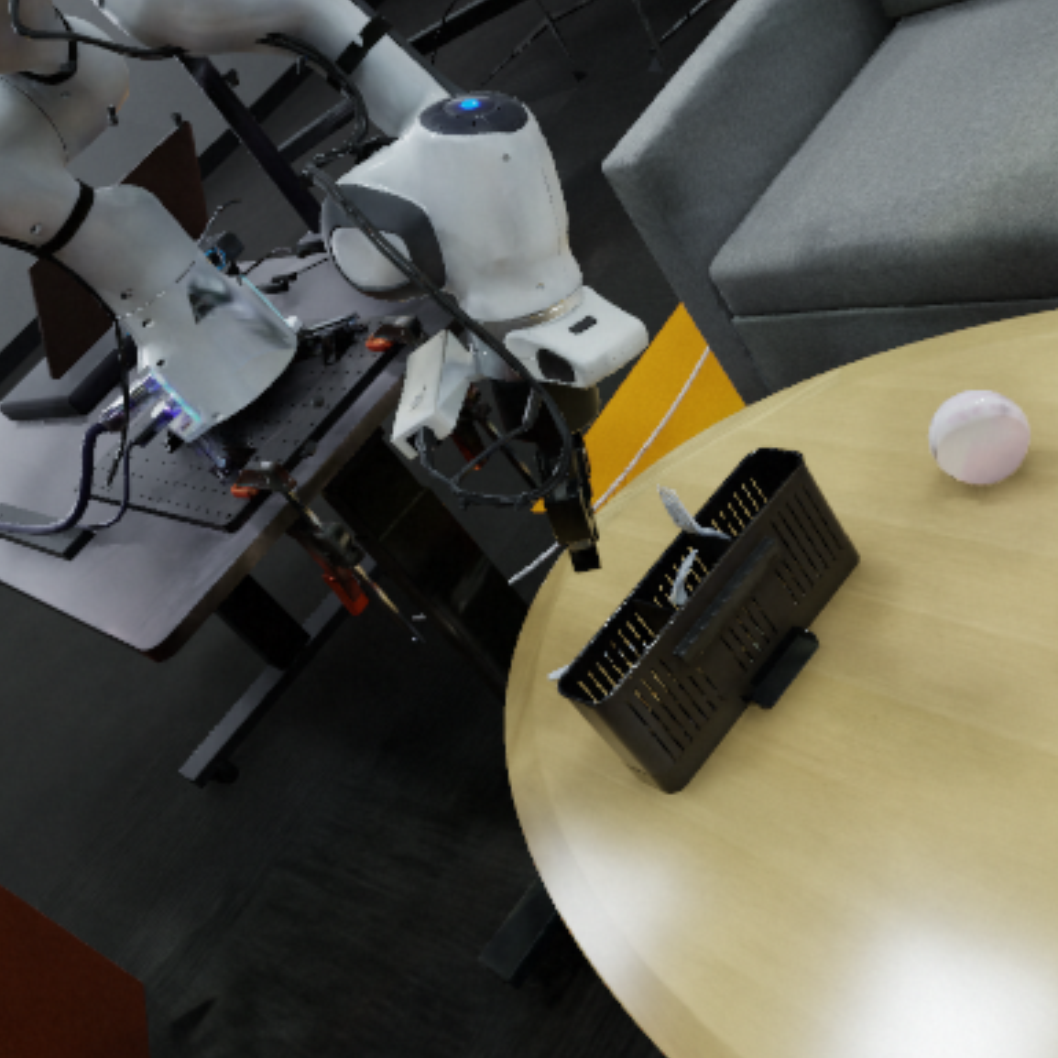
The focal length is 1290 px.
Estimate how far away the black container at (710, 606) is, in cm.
99.7
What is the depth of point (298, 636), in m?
2.461
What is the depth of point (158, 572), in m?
1.299
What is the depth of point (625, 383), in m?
2.621
